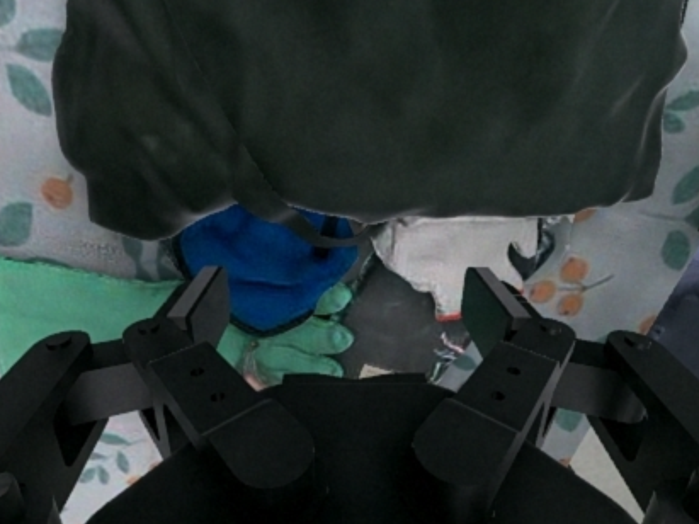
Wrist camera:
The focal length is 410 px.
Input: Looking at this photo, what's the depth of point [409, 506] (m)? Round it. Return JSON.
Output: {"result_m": 0.06}
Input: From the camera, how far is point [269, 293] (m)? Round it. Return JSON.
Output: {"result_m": 0.30}
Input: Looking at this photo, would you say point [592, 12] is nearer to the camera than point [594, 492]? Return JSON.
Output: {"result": false}
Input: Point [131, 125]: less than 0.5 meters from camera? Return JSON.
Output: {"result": true}
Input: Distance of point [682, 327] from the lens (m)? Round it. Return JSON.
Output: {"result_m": 0.49}
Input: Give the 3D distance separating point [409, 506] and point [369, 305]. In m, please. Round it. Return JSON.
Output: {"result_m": 0.25}
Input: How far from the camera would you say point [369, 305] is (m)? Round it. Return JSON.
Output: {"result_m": 0.31}
